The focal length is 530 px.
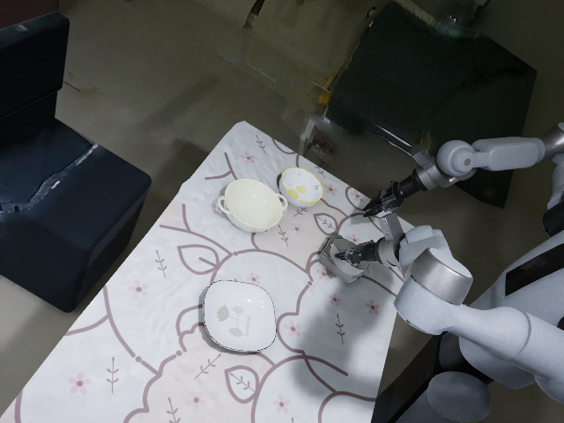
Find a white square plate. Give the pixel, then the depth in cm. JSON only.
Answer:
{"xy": [232, 322], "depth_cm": 128.1}

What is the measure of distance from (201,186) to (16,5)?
5.042 feet

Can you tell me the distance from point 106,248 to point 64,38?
0.68 m

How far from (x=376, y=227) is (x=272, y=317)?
58.0cm

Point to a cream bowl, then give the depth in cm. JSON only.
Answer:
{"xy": [246, 196], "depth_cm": 155.8}

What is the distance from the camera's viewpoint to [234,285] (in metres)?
1.32

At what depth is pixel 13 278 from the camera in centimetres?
184.8

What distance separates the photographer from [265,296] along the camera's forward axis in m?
1.33

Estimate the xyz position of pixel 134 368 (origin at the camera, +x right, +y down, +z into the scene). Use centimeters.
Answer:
(-31.1, 33.1, 111.7)

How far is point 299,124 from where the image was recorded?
320.7cm

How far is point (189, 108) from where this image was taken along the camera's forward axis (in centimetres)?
287.2

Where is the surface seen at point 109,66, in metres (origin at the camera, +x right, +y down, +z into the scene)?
(-0.912, -0.767, 2.808)

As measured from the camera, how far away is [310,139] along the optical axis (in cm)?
316.3

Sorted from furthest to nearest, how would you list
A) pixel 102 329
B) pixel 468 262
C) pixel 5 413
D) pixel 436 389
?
pixel 468 262 → pixel 436 389 → pixel 102 329 → pixel 5 413

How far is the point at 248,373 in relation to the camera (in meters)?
1.22

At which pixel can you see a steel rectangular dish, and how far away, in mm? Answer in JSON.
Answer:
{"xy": [333, 268], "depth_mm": 1505}

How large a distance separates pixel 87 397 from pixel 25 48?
0.98 m

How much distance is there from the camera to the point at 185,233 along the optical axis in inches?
54.73

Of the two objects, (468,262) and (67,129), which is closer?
(67,129)

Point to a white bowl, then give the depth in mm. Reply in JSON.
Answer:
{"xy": [303, 186], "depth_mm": 1699}

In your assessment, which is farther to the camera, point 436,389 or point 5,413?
point 436,389
